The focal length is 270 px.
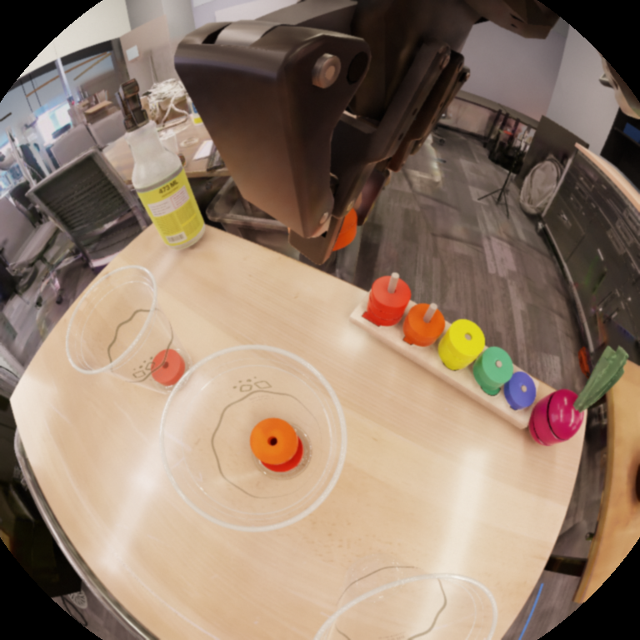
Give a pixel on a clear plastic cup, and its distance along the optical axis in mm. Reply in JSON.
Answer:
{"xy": [222, 491], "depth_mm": 120}

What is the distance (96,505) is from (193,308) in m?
0.256

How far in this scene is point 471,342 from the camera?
8.05 inches

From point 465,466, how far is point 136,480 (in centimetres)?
30.6

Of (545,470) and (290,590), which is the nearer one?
(290,590)

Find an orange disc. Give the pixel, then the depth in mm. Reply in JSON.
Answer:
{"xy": [429, 335], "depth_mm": 221}

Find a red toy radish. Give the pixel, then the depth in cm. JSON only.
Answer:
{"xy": [542, 422], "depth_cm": 17.2}

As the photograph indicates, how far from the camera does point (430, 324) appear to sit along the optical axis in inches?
8.93

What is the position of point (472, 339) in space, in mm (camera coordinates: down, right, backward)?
(17, 133, -206)

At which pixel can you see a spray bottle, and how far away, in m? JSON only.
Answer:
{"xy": [157, 197], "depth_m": 0.254}

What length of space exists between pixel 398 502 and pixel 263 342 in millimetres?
194

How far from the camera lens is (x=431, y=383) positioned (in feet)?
0.757

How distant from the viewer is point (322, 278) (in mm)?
299

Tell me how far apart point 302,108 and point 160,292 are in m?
0.336

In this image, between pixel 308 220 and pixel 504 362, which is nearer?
pixel 308 220

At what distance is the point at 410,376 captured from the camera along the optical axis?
0.773 ft

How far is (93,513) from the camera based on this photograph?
0.152 m

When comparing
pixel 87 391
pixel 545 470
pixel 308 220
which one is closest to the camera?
pixel 308 220

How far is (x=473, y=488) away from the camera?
0.175 metres

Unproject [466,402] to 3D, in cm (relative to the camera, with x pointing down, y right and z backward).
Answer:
(7.8, 13.9, -21.9)

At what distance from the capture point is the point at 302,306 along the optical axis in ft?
0.919
